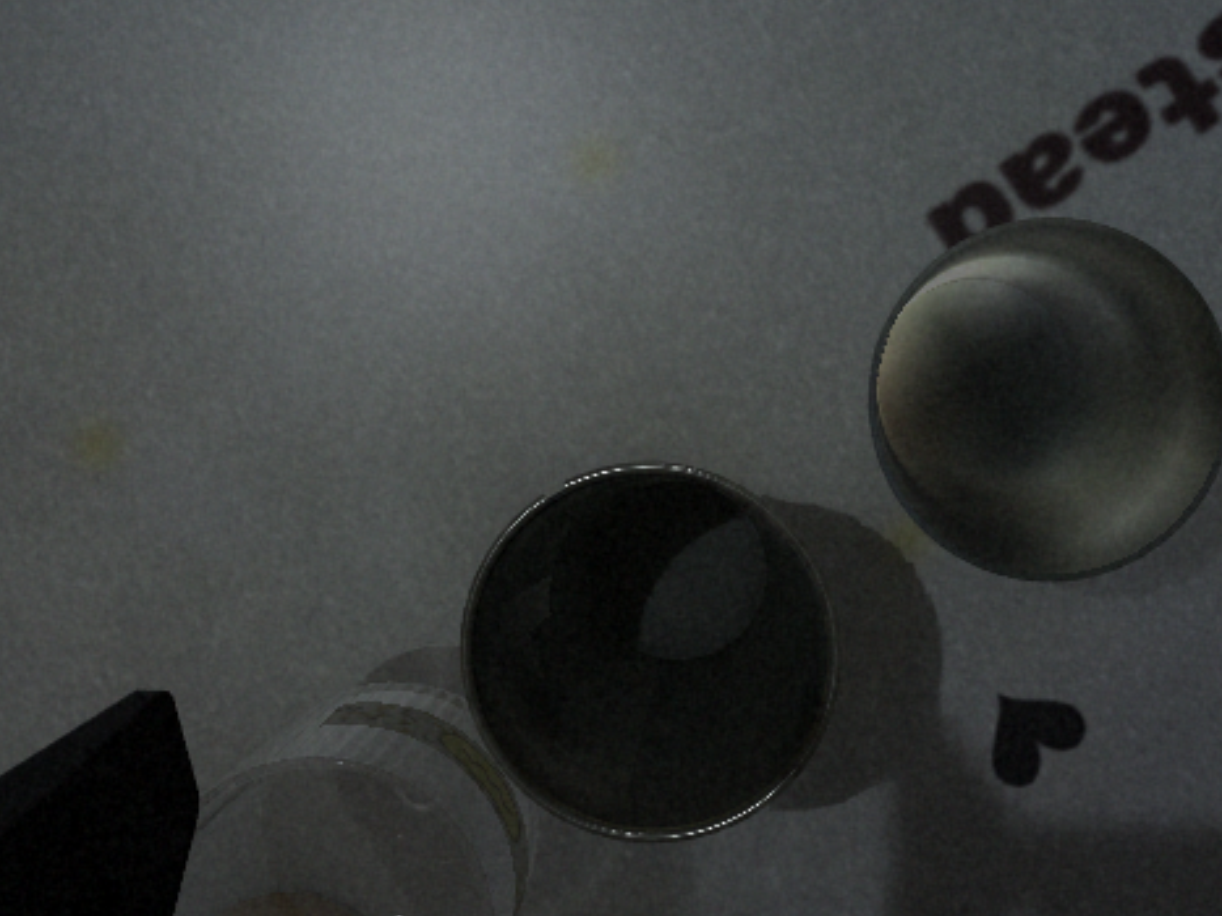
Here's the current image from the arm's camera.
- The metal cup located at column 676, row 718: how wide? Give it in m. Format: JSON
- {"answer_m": 0.080}
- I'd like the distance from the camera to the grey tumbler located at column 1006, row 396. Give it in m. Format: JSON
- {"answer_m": 0.400}
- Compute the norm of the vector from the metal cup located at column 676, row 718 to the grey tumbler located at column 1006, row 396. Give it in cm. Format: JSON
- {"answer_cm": 12.5}
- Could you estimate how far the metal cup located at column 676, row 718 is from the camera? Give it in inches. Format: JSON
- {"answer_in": 14.2}
